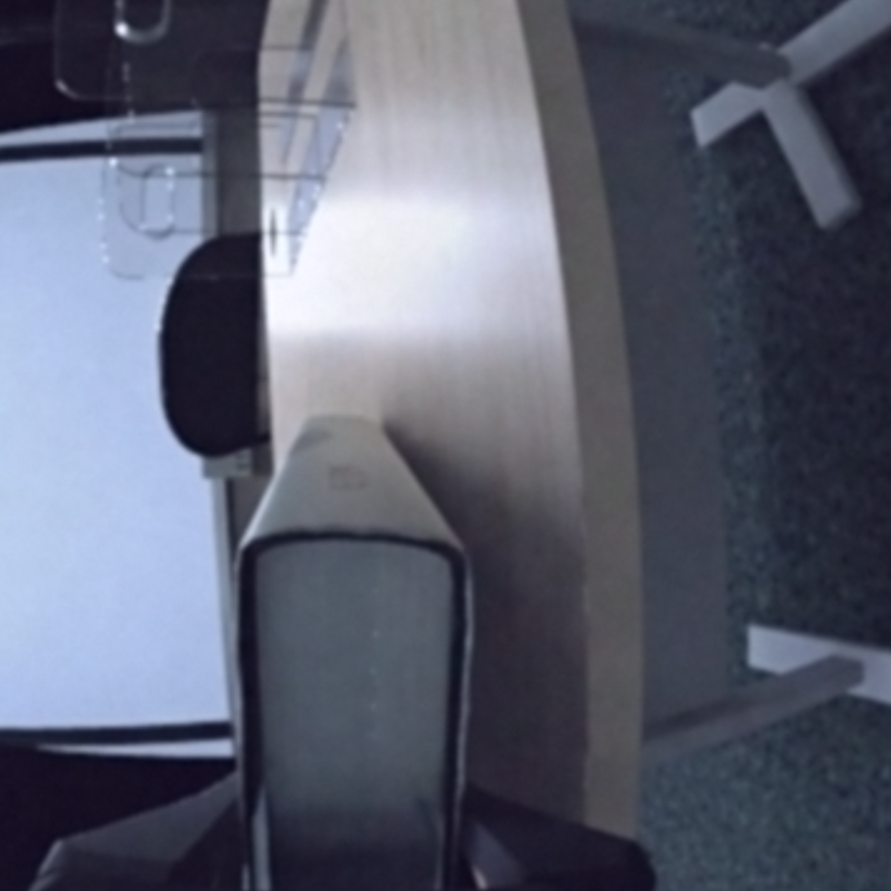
To center on pixel (487,56), the arm must translate right.
For the arm to point straight at pixel (487,56), its up/down shift in the gripper's own frame is 0.185 m up.
The in-plane displacement between the gripper axis and pixel (330,408) amounts to 0.008 m to the left and 0.069 m up.
Pixel (487,56) appears at a camera distance of 0.183 m.
